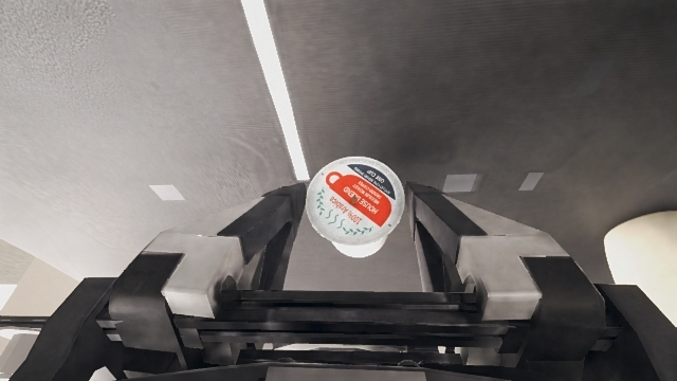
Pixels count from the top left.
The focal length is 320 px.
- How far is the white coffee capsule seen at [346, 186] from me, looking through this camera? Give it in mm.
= 166
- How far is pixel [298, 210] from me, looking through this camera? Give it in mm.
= 151
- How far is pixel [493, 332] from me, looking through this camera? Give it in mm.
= 78
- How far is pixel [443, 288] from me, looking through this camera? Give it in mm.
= 119
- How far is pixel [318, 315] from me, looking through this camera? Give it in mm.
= 80
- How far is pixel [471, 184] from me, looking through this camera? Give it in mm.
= 226
